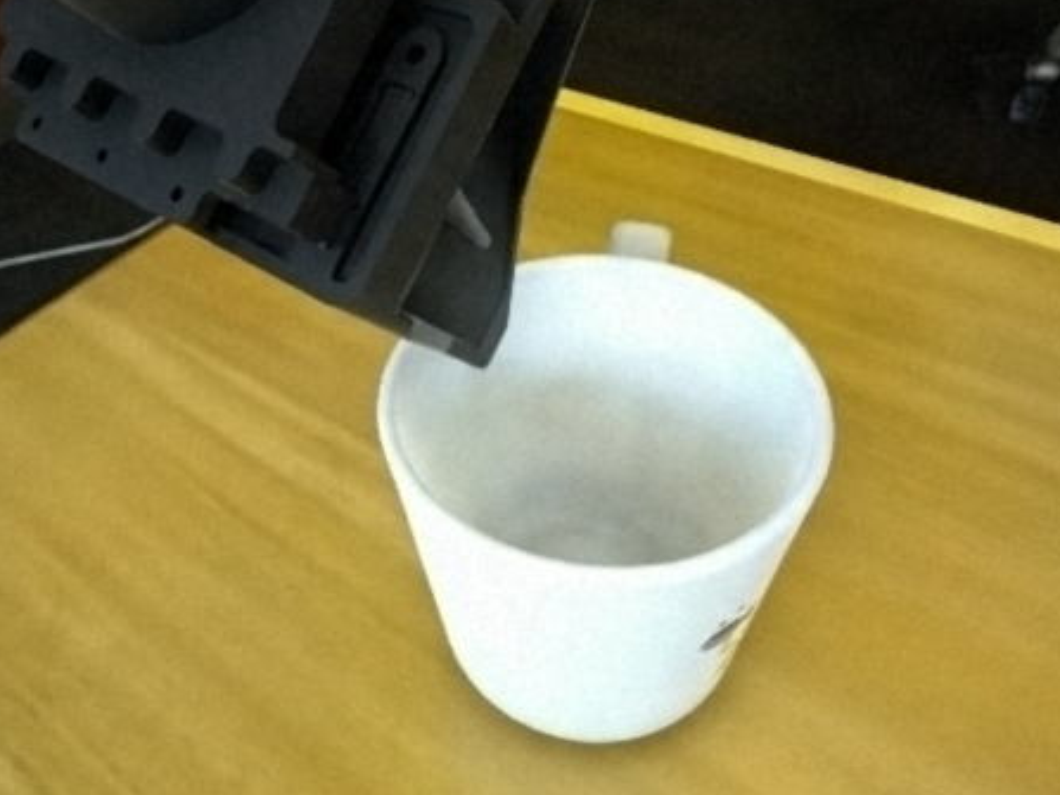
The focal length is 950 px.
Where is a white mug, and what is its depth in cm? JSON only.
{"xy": [627, 378], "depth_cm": 25.5}
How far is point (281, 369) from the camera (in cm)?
34.6
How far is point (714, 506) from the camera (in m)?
0.252
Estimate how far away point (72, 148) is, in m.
0.158
